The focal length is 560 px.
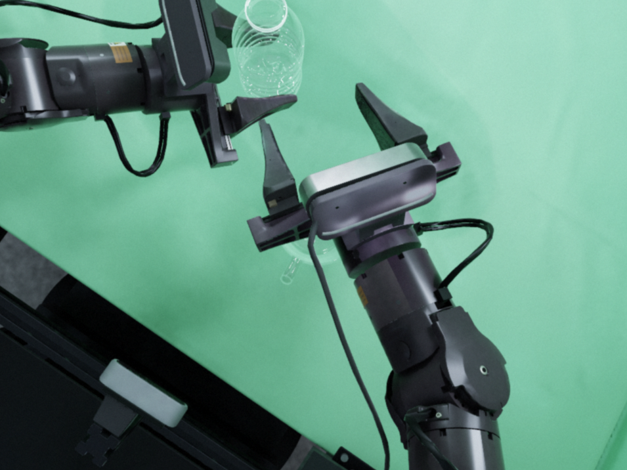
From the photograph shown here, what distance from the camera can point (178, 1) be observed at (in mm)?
413

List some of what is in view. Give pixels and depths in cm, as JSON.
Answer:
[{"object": "clear water bottle", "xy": [276, 70], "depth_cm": 44.8}]

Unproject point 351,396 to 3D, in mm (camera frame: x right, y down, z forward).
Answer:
(45, 191, 655)

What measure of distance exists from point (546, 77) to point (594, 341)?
329 millimetres

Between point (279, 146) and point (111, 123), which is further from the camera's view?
point (279, 146)

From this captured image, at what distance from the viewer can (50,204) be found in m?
0.646

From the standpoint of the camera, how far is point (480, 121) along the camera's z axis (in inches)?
26.66

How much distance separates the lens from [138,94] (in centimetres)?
46.0

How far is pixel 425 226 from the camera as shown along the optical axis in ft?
1.332

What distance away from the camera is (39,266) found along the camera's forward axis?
137.4cm

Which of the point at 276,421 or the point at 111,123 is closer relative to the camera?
the point at 111,123

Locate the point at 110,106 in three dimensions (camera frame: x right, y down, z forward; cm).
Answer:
(-16.6, -10.5, 45.7)

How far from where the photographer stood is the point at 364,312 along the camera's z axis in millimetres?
660

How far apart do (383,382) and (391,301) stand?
0.324 m

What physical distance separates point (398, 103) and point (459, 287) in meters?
0.234

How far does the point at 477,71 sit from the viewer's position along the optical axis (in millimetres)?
680

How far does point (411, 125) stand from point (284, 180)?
0.338ft

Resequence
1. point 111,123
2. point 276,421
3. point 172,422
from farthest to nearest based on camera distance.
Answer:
point 276,421
point 172,422
point 111,123
